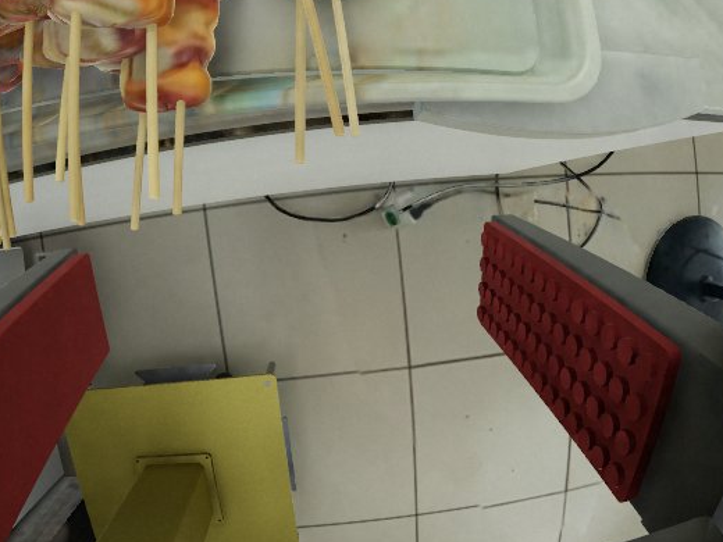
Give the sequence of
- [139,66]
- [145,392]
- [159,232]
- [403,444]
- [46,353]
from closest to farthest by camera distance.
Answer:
[46,353]
[139,66]
[145,392]
[159,232]
[403,444]

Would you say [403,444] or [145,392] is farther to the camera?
[403,444]

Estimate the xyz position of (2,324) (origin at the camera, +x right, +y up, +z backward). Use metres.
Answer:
(-0.048, -0.006, -0.058)

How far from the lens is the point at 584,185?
129.2 cm

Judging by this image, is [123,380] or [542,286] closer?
[542,286]

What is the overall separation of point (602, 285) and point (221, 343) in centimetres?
129.6

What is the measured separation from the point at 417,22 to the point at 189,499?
0.901 meters

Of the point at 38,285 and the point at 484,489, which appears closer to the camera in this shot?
the point at 38,285

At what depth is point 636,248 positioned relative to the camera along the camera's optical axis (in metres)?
1.352

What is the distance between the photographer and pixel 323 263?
4.222 ft

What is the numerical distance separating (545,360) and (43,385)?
7.5 cm

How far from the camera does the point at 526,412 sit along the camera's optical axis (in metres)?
1.375

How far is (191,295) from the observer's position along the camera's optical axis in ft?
4.160

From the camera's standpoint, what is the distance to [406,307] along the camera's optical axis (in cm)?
131.5

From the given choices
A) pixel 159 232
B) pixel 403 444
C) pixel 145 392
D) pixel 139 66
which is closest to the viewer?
pixel 139 66

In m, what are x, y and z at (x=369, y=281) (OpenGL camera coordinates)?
(0.019, -0.026, -1.301)

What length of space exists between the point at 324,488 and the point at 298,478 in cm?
7.9

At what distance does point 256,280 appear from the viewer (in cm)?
127.8

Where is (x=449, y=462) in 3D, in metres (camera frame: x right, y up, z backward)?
(0.254, -0.524, -1.373)

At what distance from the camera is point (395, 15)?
0.897 ft

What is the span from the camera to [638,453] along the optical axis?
5.3 cm

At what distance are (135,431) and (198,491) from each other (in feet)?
0.661
